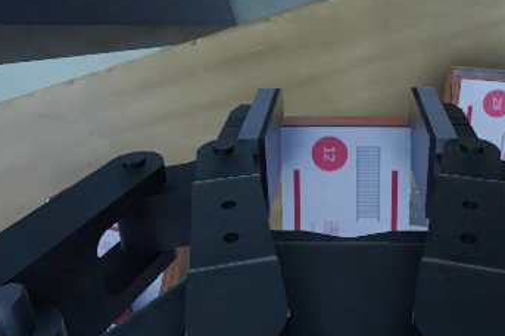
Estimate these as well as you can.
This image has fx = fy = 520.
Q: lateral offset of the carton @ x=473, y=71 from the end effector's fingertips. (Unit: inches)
Right 2.0 in
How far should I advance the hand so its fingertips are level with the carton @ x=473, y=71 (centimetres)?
5.9 cm
